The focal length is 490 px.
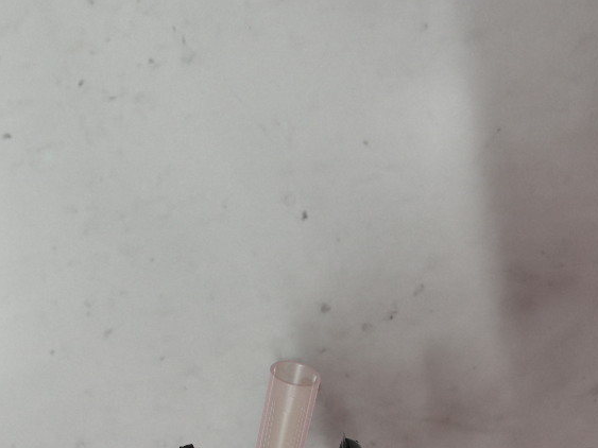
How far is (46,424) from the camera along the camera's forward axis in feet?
0.452

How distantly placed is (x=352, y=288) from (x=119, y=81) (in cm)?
8.8

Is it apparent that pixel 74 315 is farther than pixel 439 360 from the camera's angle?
No

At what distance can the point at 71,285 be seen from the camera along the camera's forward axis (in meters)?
0.131

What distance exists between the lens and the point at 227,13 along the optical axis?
0.125 m

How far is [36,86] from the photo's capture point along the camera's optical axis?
0.119m

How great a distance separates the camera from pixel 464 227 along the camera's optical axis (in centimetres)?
15.4

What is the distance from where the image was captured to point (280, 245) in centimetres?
14.2

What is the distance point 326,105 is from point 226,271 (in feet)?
0.178

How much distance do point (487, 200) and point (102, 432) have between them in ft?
0.450

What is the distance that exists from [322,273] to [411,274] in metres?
0.029

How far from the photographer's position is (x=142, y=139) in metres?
0.127

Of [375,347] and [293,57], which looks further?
[375,347]

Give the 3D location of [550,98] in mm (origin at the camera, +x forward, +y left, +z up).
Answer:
(150, -74, 37)

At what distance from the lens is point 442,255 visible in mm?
154

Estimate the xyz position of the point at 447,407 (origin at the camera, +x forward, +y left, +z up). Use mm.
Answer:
(167, -51, -63)

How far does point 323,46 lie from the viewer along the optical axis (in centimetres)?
13.2

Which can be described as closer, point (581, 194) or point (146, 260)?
point (146, 260)

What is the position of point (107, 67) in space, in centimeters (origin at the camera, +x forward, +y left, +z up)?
(12.2, 4.8, 3.9)

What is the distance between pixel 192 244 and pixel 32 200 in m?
0.043

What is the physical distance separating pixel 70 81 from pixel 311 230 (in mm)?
75
